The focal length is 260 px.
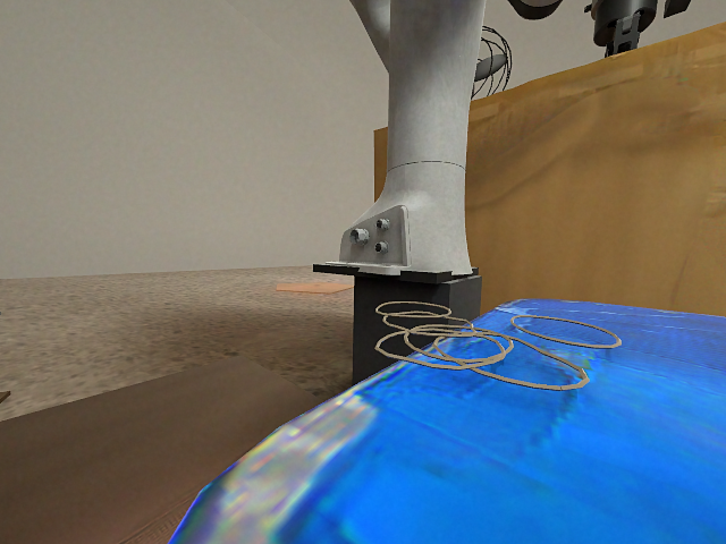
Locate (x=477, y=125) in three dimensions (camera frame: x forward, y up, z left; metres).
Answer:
(0.470, 0.267, -0.207)

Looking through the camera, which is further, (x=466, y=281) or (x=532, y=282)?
(x=532, y=282)

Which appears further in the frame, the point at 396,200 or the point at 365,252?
the point at 365,252

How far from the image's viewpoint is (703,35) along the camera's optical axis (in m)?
0.316

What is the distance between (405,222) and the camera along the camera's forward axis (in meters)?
0.315

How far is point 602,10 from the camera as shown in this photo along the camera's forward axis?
0.433 meters

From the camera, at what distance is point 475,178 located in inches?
18.61

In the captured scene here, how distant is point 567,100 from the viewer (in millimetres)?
393

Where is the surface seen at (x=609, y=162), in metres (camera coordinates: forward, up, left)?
(0.366, 0.155, -0.350)

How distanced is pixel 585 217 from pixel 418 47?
331 mm

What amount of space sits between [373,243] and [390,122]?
6.51 inches

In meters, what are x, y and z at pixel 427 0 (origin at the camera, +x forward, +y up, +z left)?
(0.264, 0.278, -0.066)

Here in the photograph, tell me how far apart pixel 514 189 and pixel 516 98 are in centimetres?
15.3

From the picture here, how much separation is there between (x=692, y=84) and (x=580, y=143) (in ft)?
0.377

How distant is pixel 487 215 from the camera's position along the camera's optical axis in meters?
0.463

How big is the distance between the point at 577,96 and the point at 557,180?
0.122 m

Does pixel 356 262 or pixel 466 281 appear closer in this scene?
pixel 466 281

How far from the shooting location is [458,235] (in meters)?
0.334

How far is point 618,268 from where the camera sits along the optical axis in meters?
0.362

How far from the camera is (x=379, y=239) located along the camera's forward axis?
0.352 meters

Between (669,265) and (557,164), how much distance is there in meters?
0.196
